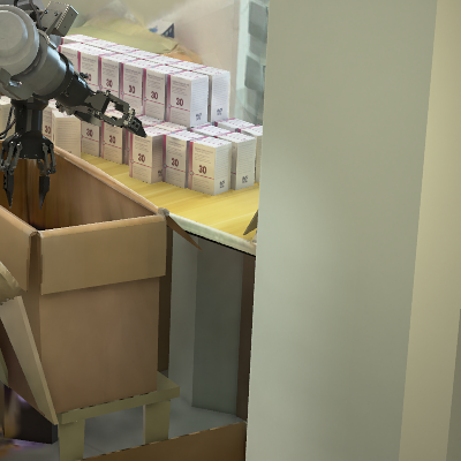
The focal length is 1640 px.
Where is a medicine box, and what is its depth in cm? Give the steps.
Position in the image: (150, 108)
Endpoints: (148, 116), (164, 64)
Size in pixels = √((164 − 148)² + (116 − 64)²) = 54 px
Physical size ≈ 10.5 cm
Depth = focal length × physical size / size in pixels = 1640 × 10.5 / 54 = 318.9 cm
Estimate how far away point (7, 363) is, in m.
2.851
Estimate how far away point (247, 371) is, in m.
3.583
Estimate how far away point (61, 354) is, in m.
2.736
